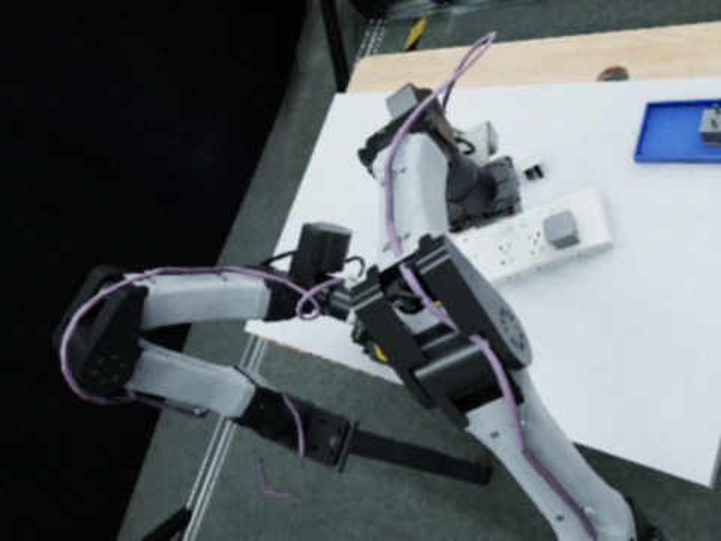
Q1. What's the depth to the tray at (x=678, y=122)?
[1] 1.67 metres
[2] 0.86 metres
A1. [2] 0.86 metres

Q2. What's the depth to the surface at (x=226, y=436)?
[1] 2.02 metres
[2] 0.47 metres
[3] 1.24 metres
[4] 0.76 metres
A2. [1] 2.02 metres

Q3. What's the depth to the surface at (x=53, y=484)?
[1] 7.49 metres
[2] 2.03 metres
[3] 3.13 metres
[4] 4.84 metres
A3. [2] 2.03 metres

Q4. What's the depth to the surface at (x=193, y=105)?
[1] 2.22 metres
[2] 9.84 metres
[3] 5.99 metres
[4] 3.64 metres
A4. [1] 2.22 metres

